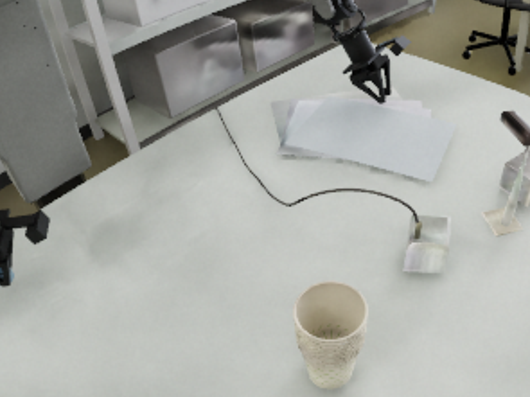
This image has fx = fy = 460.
the cream cup physical width - 6.8cm
